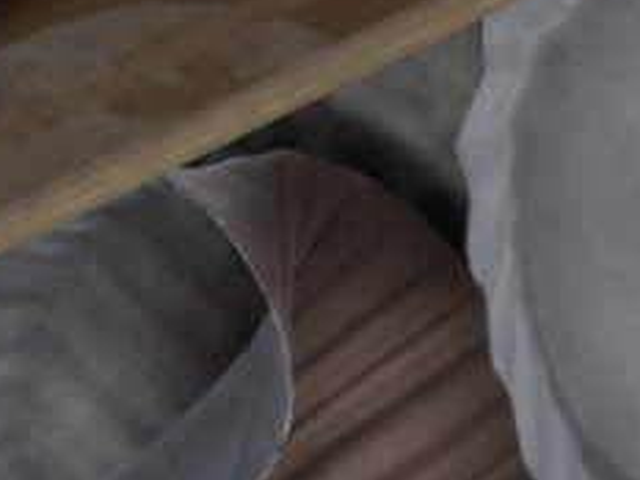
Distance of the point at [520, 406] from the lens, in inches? 4.5 in, roughly.
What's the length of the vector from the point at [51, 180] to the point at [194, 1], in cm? Best guess: 1.8 cm.
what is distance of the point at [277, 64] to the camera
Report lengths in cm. I'd estimate 9.4 cm.
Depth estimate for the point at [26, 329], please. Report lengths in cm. The point at [26, 329] sits about 14.3 cm away.
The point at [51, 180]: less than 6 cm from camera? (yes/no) No
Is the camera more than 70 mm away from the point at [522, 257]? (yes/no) Yes
